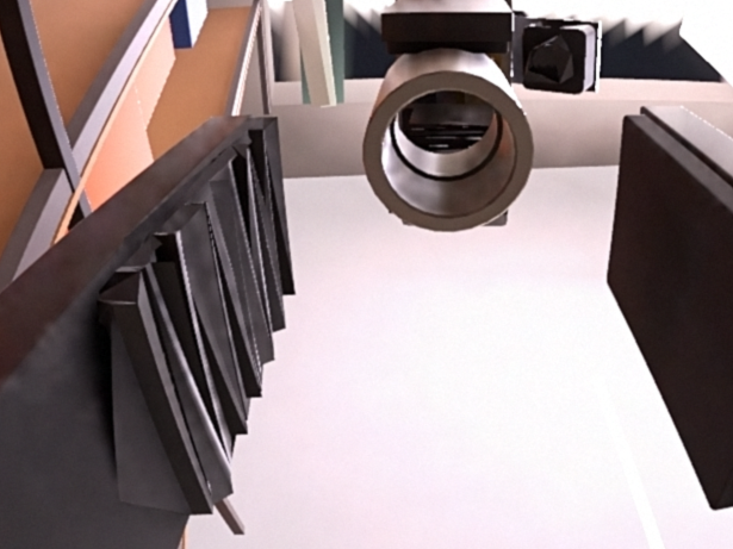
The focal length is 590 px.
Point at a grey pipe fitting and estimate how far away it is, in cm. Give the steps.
Position in the image: (476, 180)
Edge pixels: (448, 48), (448, 231)
Apparent span = 231 − 48 = 183 px
Actual span ≈ 3.8 cm
Depth = focal length × actual span / apparent span = 590 × 3.8 / 183 = 12.3 cm
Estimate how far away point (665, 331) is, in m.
0.063
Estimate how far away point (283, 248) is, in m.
0.083
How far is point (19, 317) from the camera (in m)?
0.034
